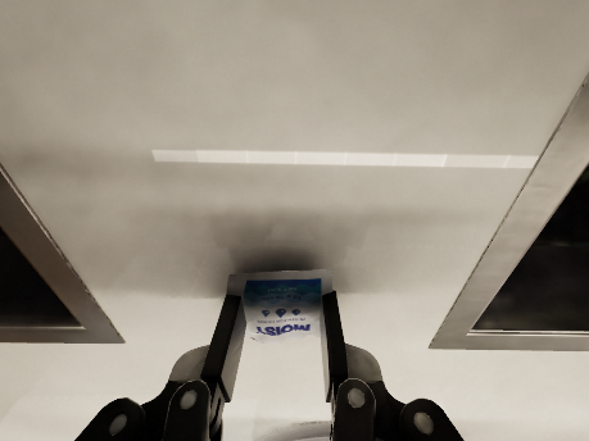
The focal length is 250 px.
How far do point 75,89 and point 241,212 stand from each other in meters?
0.060

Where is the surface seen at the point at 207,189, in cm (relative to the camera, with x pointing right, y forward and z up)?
(-3.1, 9.2, 1.2)

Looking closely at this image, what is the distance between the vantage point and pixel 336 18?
0.204 feet

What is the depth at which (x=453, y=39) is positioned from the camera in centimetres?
6.4

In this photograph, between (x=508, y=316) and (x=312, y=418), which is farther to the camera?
(x=312, y=418)

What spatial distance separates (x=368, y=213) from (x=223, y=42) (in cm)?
7.1

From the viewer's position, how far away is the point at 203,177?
90 millimetres

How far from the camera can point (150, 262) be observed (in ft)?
0.378

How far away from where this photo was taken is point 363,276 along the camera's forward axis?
4.60 inches

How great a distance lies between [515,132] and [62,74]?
136 mm

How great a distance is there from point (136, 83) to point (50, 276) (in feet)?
0.343

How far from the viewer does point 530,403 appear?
0.641 ft

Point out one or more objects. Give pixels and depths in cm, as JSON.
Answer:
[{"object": "white sachet", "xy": [297, 304], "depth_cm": 11.4}]

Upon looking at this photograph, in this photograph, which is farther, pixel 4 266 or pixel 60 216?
pixel 4 266

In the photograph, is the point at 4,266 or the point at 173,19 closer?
the point at 173,19

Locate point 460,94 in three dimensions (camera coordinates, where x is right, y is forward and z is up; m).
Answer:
(0.048, 0.071, 0.037)

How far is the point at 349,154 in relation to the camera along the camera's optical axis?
8.3cm

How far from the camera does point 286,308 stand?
11.6cm
